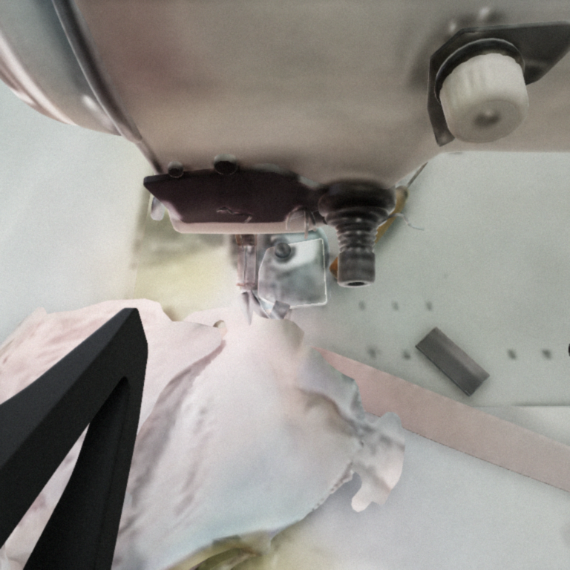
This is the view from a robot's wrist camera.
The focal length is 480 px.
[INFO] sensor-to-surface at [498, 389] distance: 25.2 centimeters
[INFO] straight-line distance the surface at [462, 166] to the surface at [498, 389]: 14.9 centimeters
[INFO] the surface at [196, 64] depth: 10.4 centimeters
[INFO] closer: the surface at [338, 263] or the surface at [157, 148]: the surface at [157, 148]
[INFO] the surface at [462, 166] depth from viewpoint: 32.0 centimeters
